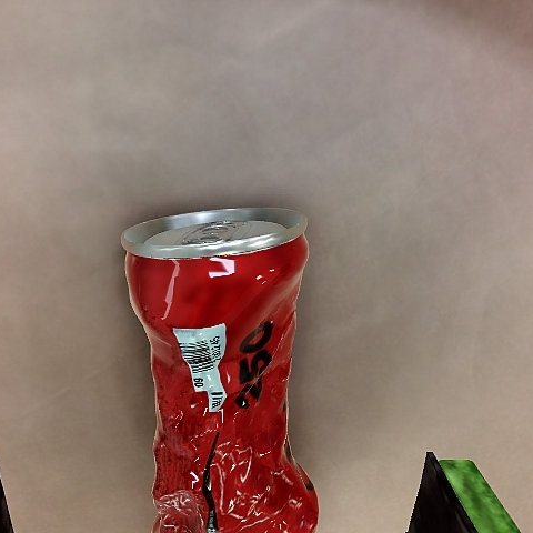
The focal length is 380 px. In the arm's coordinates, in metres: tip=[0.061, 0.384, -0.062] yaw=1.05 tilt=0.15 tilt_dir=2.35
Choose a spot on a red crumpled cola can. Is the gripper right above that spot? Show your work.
Red crumpled cola can: pixel (225, 270)
Going straight down, the gripper lands at: (216, 396)
Offset right in the image ≈ 0.002 m
Offset up in the image ≈ 0.036 m
Image right, in the arm's axes = (cos(yaw), sin(yaw)) = (cos(1.05), sin(1.05)) = (0.498, 0.867)
Image up, in the arm's axes = (-sin(yaw), cos(yaw)) = (-0.867, 0.498)
Move = offset right × image right + offset up × image up = 0.002 × (0.498, 0.867) + 0.036 × (-0.867, 0.498) = (-0.030, 0.020) m
New position = tip + move = (0.061, 0.384) + (-0.030, 0.020) = (0.031, 0.404) m
Distance to move = √((-0.030)² + 0.020²) = 0.036 m
Lined up (within 0.02 m)? 0.036 ≥ 0.02, so no
